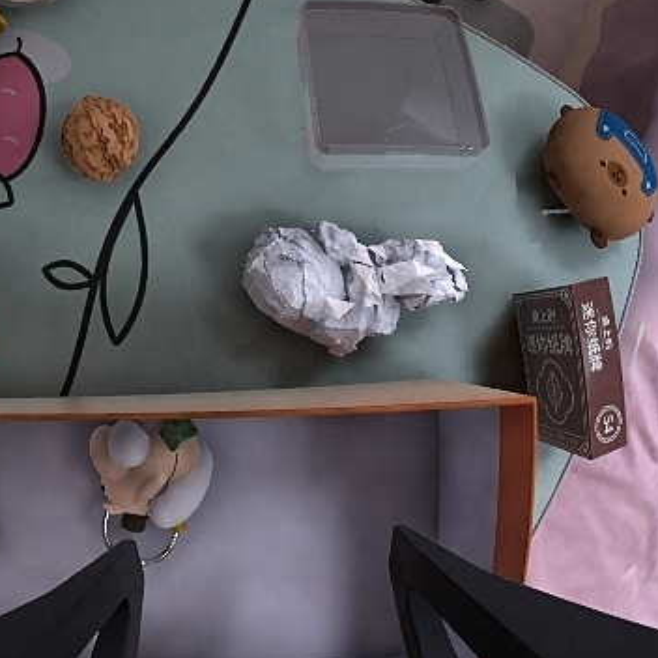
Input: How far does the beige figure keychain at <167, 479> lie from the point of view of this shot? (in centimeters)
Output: 13.9
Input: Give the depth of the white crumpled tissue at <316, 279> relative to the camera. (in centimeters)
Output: 15.1
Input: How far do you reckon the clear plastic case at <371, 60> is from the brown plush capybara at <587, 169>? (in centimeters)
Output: 9.3
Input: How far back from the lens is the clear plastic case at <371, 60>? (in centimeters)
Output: 15.6
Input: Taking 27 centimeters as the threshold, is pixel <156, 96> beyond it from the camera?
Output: No.
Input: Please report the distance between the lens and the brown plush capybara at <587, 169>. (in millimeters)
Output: 167
